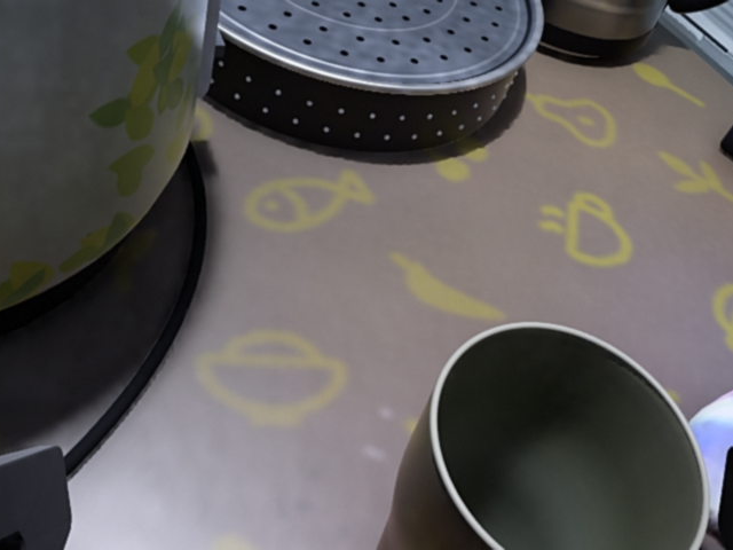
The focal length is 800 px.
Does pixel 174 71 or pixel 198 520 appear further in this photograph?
pixel 198 520

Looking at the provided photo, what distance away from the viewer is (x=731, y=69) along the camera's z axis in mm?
789

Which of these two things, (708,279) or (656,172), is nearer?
(708,279)

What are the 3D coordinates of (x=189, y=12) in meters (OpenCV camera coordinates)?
(-0.057, -0.084, 0.257)

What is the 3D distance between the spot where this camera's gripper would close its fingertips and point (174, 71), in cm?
18.7

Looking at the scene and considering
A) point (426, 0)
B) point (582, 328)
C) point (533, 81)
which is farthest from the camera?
point (533, 81)

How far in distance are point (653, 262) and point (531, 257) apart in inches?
2.98

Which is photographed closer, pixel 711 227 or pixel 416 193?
pixel 416 193

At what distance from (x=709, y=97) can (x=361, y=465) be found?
41.0cm

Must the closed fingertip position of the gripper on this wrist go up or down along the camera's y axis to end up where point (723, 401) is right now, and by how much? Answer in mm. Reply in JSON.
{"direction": "down", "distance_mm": 22}

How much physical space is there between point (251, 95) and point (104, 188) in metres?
0.168

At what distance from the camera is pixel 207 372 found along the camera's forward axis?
32.5 cm

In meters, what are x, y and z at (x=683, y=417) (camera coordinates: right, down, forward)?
(0.086, 0.039, 0.215)

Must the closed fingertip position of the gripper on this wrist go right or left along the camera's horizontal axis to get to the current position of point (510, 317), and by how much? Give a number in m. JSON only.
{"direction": "right", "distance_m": 0.066}

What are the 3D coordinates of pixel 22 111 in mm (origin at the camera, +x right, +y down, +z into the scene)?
(-90, -43, 211)

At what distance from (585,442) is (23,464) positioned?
182 mm

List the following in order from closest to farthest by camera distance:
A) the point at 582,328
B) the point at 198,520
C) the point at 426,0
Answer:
the point at 198,520 < the point at 582,328 < the point at 426,0

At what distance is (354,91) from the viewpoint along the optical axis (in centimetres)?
39.9

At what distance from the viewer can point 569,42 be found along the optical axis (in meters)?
0.537

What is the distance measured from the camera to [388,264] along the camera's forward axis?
387 millimetres

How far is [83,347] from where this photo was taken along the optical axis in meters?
0.318

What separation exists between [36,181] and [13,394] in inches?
4.08

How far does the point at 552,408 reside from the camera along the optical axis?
0.248 meters

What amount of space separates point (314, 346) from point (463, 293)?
0.084 metres

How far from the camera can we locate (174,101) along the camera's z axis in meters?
0.277

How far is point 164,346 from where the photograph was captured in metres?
0.321

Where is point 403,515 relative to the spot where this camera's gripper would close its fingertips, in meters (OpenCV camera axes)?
(0.006, 0.033, 0.093)
